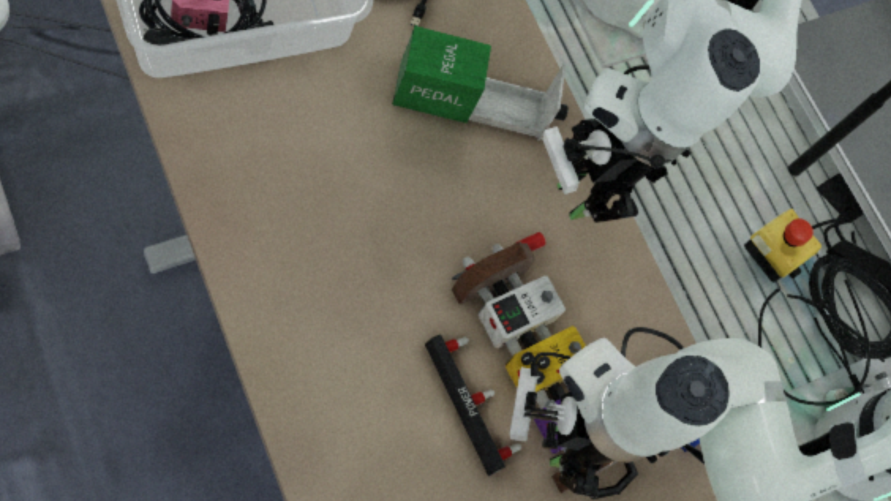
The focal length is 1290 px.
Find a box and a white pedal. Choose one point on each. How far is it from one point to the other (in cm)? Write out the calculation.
Box: at (447, 71), depth ≈ 174.7 cm
White pedal: at (507, 315), depth ≈ 166.5 cm
Offset in the image plane ≈ 32.8 cm
Depth offset = 174.7 - 166.5 = 8.2 cm
Distance = sqrt(offset in the image plane^2 + depth offset^2) = sqrt(32.8^2 + 8.2^2) = 33.8 cm
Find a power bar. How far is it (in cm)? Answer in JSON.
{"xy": [476, 424], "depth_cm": 161.9}
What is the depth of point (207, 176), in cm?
170.5
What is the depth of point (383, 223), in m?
1.737
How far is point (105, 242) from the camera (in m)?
2.522
